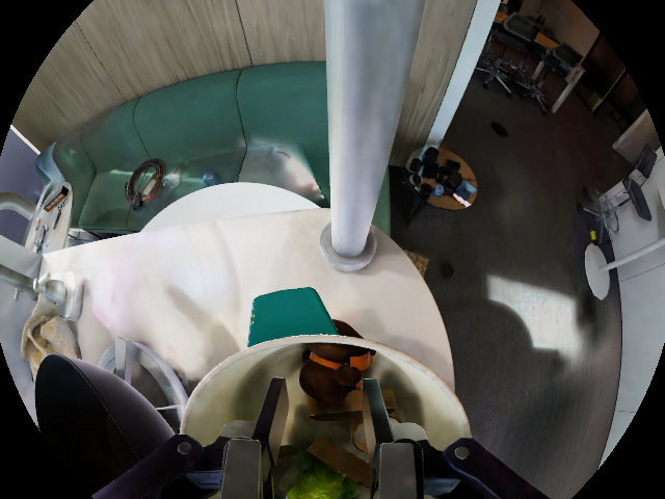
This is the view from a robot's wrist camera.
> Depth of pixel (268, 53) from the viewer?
I'd estimate 85.5 centimetres.
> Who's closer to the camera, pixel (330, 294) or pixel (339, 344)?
Pixel (339, 344).
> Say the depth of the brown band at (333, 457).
That's 9.2 centimetres.
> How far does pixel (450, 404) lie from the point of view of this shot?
7.4 centimetres, roughly.
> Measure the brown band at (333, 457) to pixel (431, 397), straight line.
roughly 6.1 centimetres
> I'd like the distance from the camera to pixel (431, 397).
Somewhere near 9.4 centimetres.
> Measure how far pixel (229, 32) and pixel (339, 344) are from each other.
Just about 132.1 centimetres.
